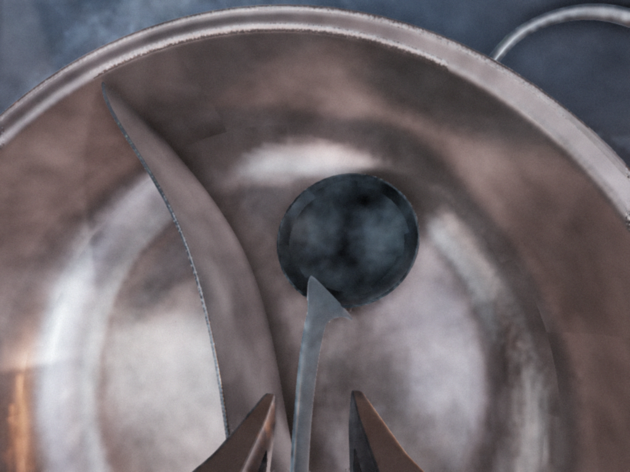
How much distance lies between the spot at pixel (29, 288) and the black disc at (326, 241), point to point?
6.4 inches
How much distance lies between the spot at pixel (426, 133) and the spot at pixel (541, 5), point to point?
2.2 inches
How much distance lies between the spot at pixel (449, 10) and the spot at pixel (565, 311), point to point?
5.3 inches
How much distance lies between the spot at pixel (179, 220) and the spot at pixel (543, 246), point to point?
5.7 inches
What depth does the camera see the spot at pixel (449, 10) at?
5.7 inches
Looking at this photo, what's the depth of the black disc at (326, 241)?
7.1 inches
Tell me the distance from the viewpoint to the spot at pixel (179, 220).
5.1 inches
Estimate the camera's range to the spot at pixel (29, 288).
7.2 inches
